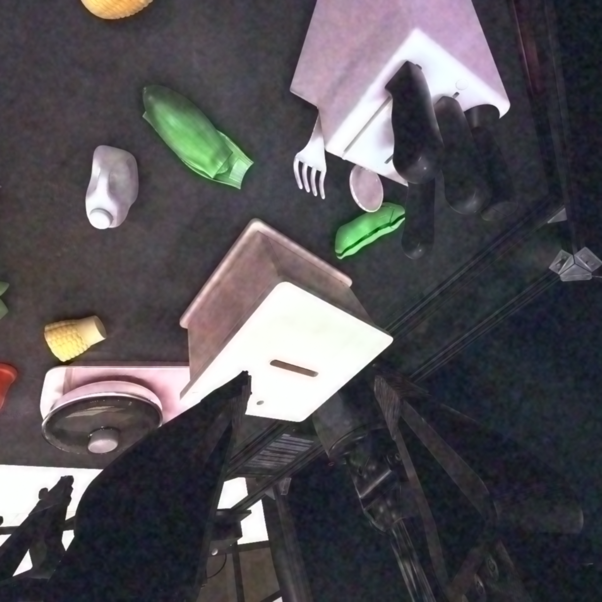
**Question:** Say the depth of pixel (151,451). In centimetres, please. No need to be exact. Digits only.
**Answer:** 8

**Question:** What's the distance to the pale yellow toy seen at (91,331) from the camera position in centimetres? No need to be exact. Digits only.
**Answer:** 28

**Question:** Is the white bottle seen at (114,189) or is the black handled knife seen at (417,158) the farther one from the camera?
**Answer:** white bottle

**Question:** Tell me which of the husk leaf seen at (183,126) and the toy knife seen at (416,204) is more distant from the lens.
**Answer:** husk leaf

**Question:** If I'm looking through this camera, how far away is the black pot lid seen at (91,419) in centimetres? No need to be exact. Digits only.
**Answer:** 32

**Question:** closer to camera: pixel (527,321) or pixel (245,75)?
**Answer:** pixel (245,75)

**Question:** Q: distance between the white bottle seen at (114,189) and the toy knife seen at (416,204) in centimetres? No need to be exact. Digits only.
**Answer:** 19

